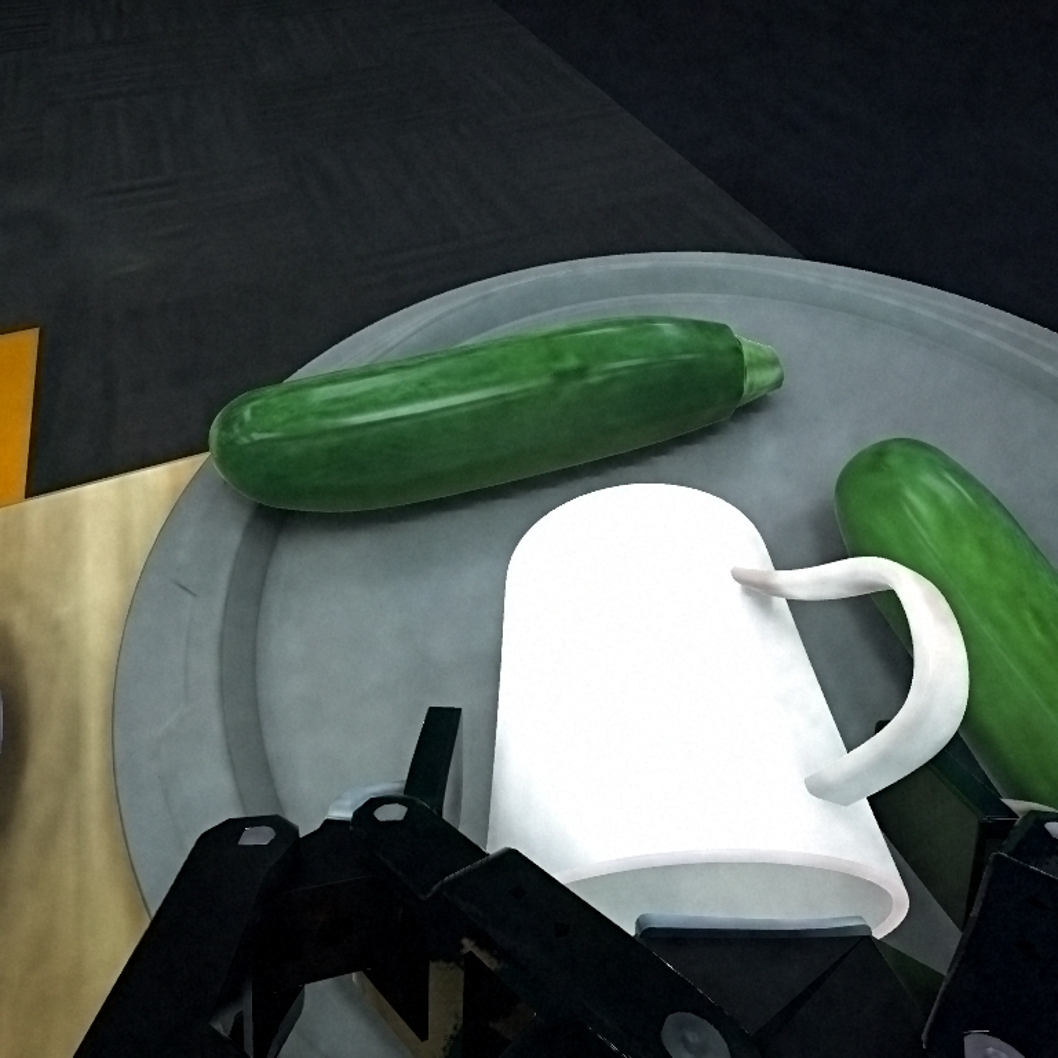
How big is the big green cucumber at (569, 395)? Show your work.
Physical span ≈ 18.4 cm
Opposite edges: (217, 469), (776, 353)
Span in pixels = √((776 − 217)² + (469 − 353)²) = 571 px
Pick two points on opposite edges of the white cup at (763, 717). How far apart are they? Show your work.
Physical span ≈ 7.6 cm
Opposite edges: (499, 698), (955, 731)
Span in pixels = √((955 − 499)² + (731 − 698)²) = 457 px
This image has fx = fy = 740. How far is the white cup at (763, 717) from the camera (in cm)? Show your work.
Depth = focal length × physical span ÷ span in pixels = 740 × 7.6 ÷ 457 = 12.3 cm
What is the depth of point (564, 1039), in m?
0.072
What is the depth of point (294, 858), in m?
0.101
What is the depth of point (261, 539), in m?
0.228
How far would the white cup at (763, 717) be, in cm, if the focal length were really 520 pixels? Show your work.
Depth = focal length × physical span ÷ span in pixels = 520 × 7.6 ÷ 457 = 8.6 cm
